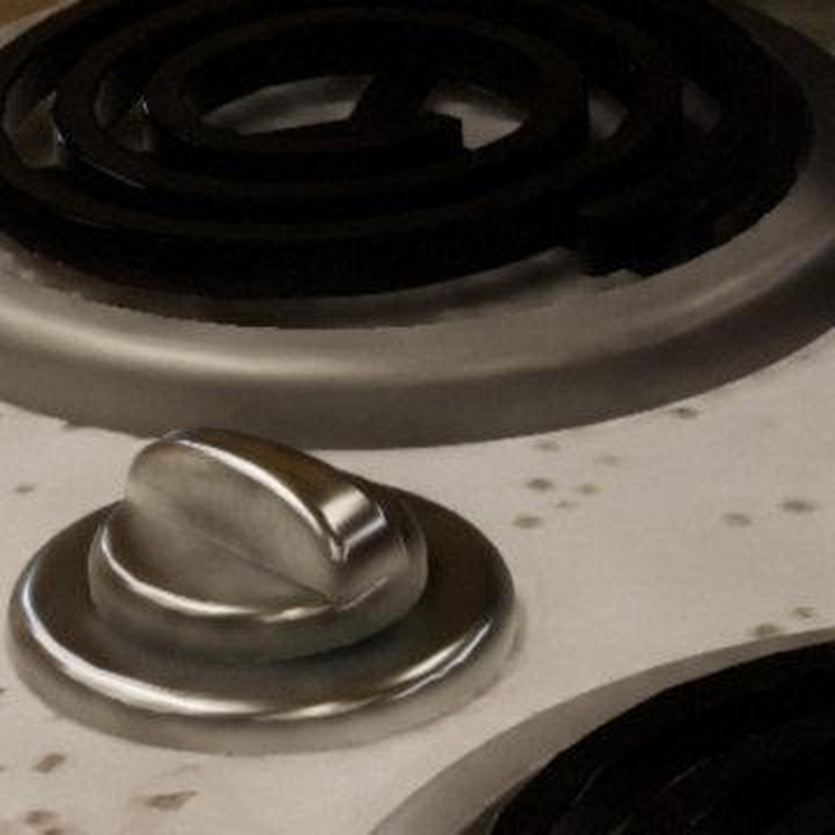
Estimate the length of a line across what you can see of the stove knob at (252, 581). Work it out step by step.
Physical size ≈ 2.4 cm
Opposite edges: (226, 660), (296, 450)
Apparent size = sqrt((296 - 226)^2 + (660 - 450)^2) = 221 px
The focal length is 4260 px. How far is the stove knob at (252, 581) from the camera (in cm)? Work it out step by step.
Distance = focal length * physical size / apparent size = 4260 * 2.4 / 221 = 46.3 cm
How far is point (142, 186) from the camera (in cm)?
51.9
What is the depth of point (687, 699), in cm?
40.1
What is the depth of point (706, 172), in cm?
51.0
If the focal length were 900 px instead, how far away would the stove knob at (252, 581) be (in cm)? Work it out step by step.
Distance = focal length * physical size / apparent size = 900 * 2.4 / 221 = 9.8 cm
